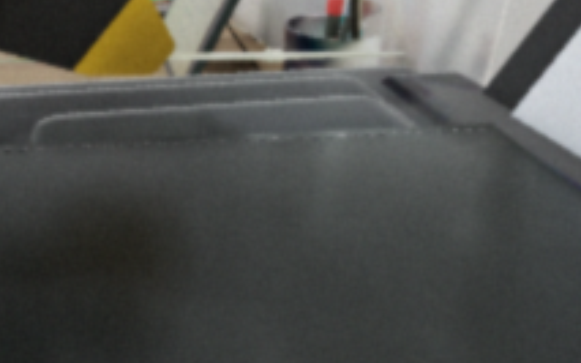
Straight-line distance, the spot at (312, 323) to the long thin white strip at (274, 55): 0.119 meters.
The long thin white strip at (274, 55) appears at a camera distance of 0.242 meters.
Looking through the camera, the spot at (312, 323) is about 0.161 meters away.
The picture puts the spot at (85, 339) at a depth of 0.148 meters.
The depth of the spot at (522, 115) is 0.309 meters.
